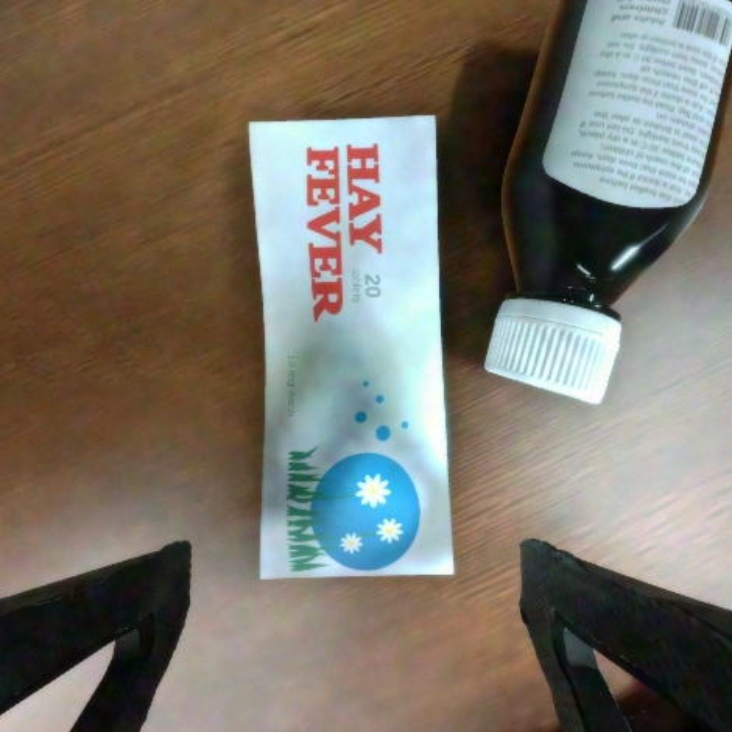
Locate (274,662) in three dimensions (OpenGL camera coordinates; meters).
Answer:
(-0.029, -0.093, -0.120)

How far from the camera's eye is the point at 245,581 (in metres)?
0.117

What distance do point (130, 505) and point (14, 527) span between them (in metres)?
0.040

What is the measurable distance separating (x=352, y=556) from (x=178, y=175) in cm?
13.1

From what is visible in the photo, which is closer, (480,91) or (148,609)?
(148,609)

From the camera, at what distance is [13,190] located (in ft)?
0.335

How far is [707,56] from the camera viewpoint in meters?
0.058

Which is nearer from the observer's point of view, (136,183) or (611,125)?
(611,125)

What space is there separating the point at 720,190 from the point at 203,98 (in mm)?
181

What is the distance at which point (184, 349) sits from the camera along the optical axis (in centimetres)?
10.7

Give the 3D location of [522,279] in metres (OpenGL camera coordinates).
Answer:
(0.044, 0.027, -0.082)

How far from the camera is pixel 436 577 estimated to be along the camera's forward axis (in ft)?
0.374

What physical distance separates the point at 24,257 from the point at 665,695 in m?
0.183

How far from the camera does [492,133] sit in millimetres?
93

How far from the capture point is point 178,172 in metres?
0.099

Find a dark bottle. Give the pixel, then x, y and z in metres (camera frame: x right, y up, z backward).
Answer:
(650, 42), at (0.067, 0.077, -0.058)

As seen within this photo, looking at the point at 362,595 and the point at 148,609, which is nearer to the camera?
the point at 148,609

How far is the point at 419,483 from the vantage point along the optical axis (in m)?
0.083
